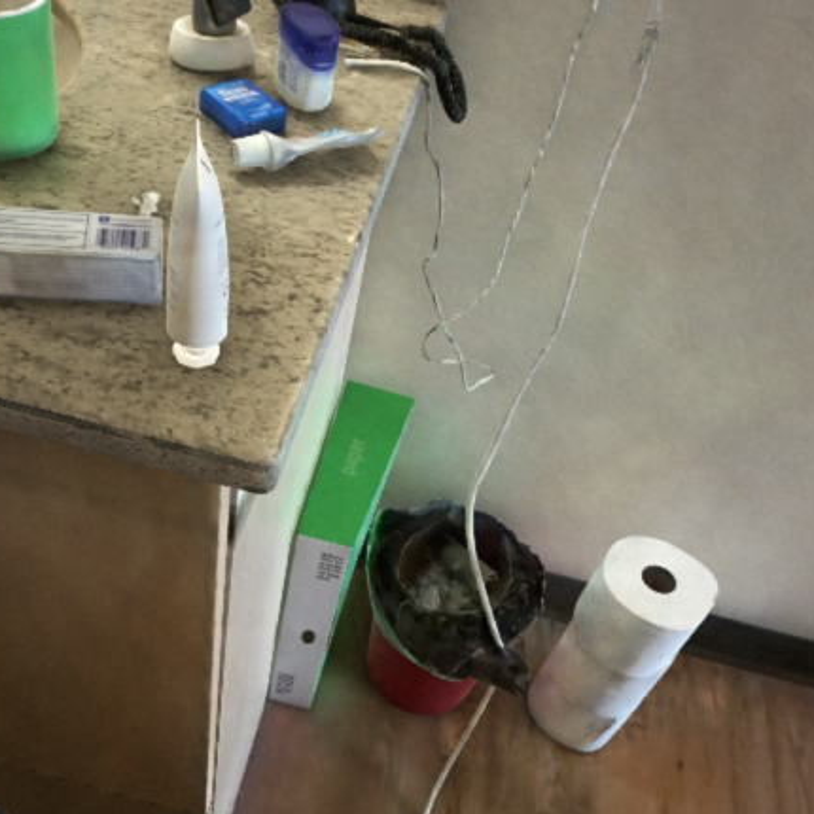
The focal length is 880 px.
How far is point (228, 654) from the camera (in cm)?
64.9
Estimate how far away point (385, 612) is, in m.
1.066
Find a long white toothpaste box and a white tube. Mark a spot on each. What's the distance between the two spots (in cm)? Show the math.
Long white toothpaste box: pixel (99, 256), depth: about 43.3 cm
White tube: pixel (205, 262), depth: about 37.8 cm
Gap in the image plane: about 6.4 cm
Depth gap = 43.3 - 37.8 = 5.5 cm
Total distance = sqrt(gap in the image plane^2 + depth gap^2) = sqrt(6.4^2 + 5.5^2) = 8.4 cm
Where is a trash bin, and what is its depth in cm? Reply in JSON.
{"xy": [442, 665], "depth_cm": 102.5}
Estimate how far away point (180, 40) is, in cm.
61.2
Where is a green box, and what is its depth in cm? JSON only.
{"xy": [324, 538], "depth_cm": 92.7}
